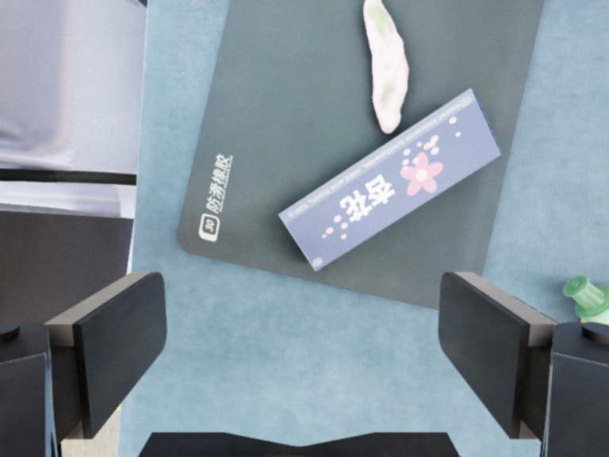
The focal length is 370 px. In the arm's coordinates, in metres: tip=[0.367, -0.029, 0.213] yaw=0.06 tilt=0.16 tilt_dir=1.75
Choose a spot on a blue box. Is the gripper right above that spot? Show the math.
Blue box: pixel (464, 138)
Where the gripper would land: (308, 259)
Error right in the picture ≈ 0.110 m
Error up in the picture ≈ 0.085 m
Picture right, in the arm's axes = (cos(yaw), sin(yaw)) = (cos(0.06), sin(0.06)) = (0.998, 0.060)
Picture up, in the arm's axes = (-sin(yaw), cos(yaw)) = (-0.060, 0.998)
Move = error right × picture right + error up × picture up = 0.110 × (0.998, 0.060) + 0.085 × (-0.060, 0.998) = (0.105, 0.091) m
New position = tip + move = (0.367, -0.029) + (0.105, 0.091) = (0.472, 0.062) m
Distance to move = √(0.105² + 0.091²) = 0.139 m
Lined up (within 0.02 m)? 0.139 ≥ 0.02, so no
